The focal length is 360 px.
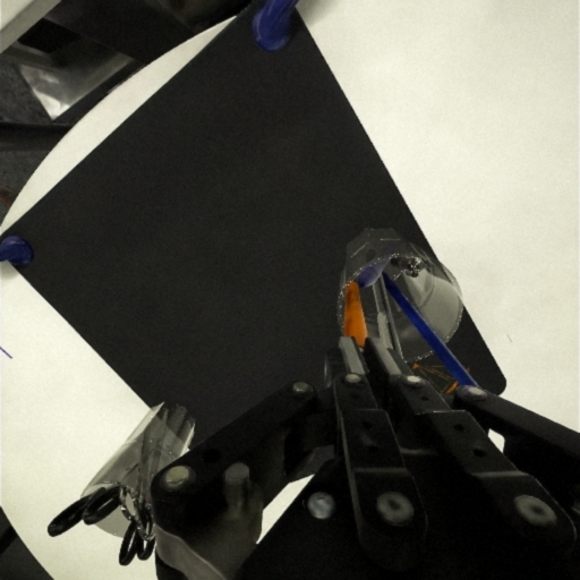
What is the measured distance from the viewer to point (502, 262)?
12.96 inches

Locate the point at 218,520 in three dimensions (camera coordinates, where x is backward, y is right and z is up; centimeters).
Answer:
(-7.7, -1.6, -5.0)

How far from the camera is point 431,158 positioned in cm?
30.2

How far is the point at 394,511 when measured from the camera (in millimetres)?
62

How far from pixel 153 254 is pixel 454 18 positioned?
1.059 ft

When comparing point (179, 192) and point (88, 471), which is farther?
point (88, 471)

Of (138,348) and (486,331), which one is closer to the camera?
(486,331)

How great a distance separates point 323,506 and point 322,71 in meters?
0.304

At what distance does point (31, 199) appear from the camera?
352 millimetres

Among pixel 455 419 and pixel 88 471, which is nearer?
pixel 455 419

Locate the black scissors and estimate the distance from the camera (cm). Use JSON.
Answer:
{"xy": [66, 517], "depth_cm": 31.3}

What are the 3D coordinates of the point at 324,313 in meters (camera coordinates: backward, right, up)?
(-0.365, 0.035, -0.024)

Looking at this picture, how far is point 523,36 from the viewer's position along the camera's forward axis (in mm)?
265

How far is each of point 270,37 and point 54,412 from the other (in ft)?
1.614

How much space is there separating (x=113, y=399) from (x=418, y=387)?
0.428 meters

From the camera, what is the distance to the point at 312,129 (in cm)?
30.1

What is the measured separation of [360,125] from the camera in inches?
11.65

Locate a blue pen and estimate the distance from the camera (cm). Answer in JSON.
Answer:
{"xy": [460, 378], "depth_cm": 20.2}

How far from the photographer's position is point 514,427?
0.101 meters
